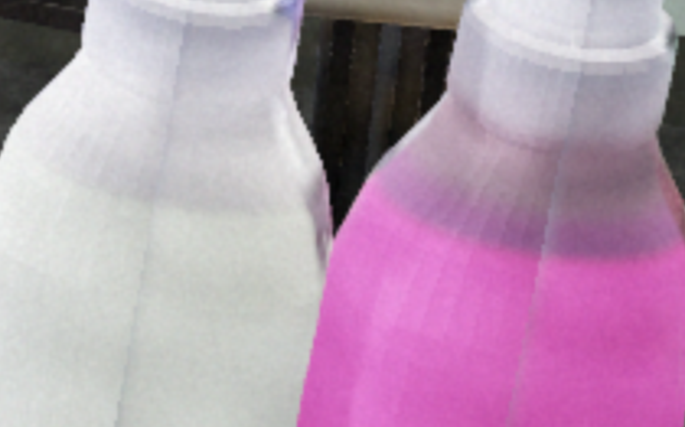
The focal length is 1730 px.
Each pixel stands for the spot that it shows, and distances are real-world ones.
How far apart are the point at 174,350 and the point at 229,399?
0.067 ft

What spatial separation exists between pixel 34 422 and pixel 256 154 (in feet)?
0.31

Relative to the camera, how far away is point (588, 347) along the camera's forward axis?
0.41 meters

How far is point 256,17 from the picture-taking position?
1.282 ft

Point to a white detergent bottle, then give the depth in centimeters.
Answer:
[135,360], 42.7 centimeters

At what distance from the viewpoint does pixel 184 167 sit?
1.327ft

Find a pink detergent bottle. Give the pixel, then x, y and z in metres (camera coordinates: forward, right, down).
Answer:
[448,272], at (0.409, 0.025, 0.014)

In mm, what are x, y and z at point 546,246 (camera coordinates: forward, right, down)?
(403, 47, 7)

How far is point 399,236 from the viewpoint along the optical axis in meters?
0.41

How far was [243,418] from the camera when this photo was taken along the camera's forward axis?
0.44m

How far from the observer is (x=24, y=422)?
44.1 cm

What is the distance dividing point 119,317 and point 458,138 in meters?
0.09

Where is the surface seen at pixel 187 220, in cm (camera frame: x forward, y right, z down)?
(41.0, -3.7, 0.2)

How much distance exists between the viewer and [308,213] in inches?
16.68

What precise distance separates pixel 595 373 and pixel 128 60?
0.437 ft

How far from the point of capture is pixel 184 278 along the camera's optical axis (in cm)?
41.6
